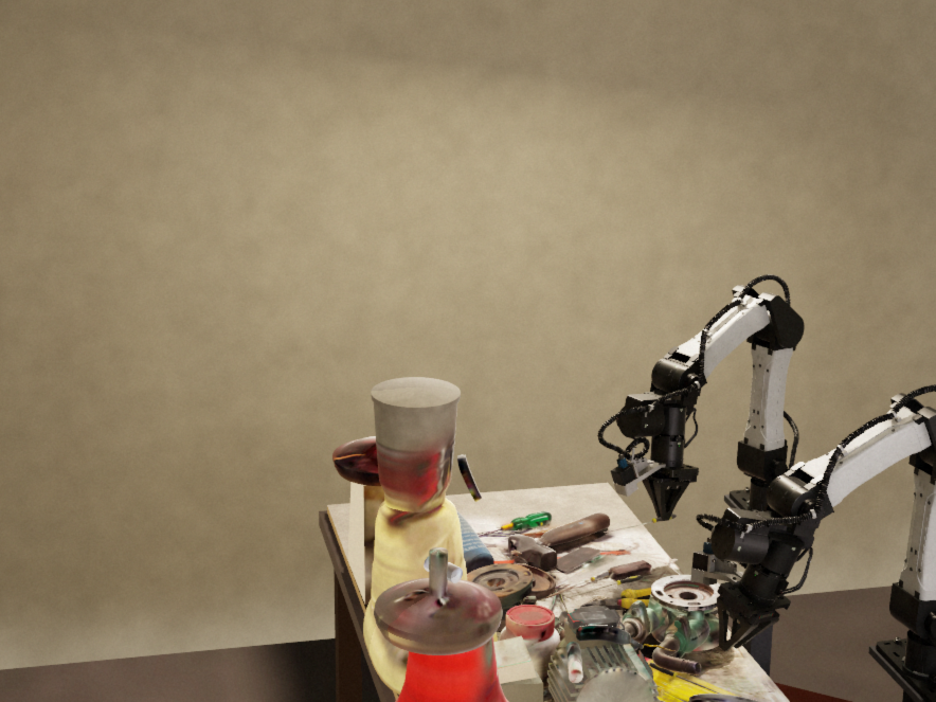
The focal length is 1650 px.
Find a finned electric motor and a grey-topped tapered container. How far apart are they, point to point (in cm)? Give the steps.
Finned electric motor: at (583, 665), depth ≈ 234.9 cm
Grey-topped tapered container: at (418, 414), depth ≈ 249.6 cm
Offset in the image plane ≈ 41.9 cm
Depth offset = 249.6 - 234.9 = 14.7 cm
Total distance = √(offset in the image plane² + depth offset²) = √(41.9² + 14.7²) = 44.4 cm
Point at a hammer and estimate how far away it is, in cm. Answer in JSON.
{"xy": [541, 546], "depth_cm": 293.4}
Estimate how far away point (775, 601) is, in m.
2.40
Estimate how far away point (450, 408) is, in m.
2.52
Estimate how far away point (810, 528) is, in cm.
232.9
